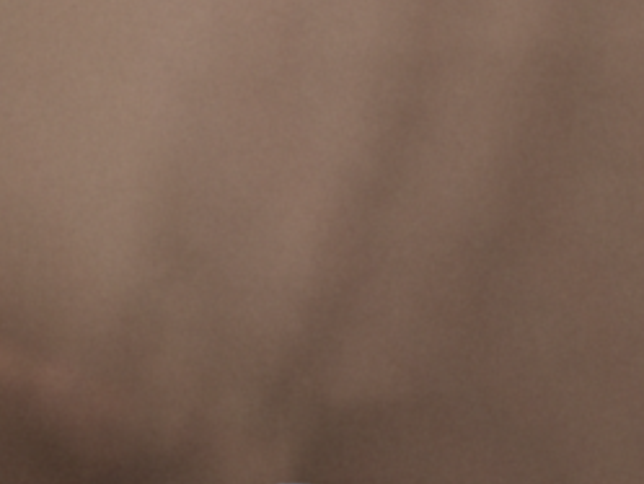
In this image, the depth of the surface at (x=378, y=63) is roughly 20.6 centimeters.
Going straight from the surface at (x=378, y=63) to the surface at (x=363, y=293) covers 4.2 centimeters.
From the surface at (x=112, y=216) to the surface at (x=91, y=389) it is 3.3 centimeters.
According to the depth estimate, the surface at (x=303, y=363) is 21.7 centimeters from the camera.
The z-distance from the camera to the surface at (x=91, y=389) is 22.2 centimeters.
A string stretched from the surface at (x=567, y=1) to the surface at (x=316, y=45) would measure 4.5 centimeters.
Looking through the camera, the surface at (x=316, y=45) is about 20.7 centimeters away.
